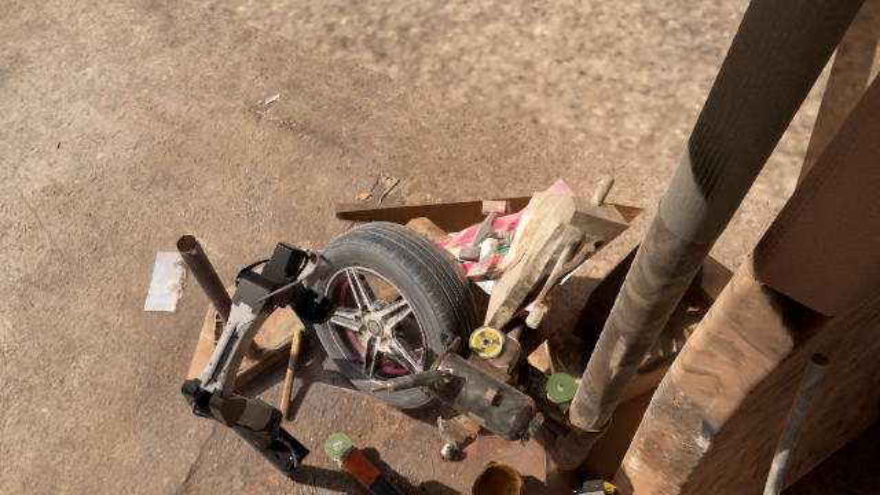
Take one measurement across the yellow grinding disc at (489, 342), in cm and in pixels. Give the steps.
Physical size ≈ 8.3 cm
Edges: (469, 342), (504, 342)
Apparent size = 504 - 469 = 35 px
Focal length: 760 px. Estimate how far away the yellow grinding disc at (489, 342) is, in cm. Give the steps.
Distance from the camera = focal length × physical size / apparent size = 760 × 8.3 / 35 = 180.2 cm
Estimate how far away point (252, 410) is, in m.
1.645
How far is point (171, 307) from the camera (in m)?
2.446
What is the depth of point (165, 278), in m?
2.500
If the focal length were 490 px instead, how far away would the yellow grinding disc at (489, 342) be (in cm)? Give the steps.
Distance from the camera = focal length × physical size / apparent size = 490 × 8.3 / 35 = 116.2 cm
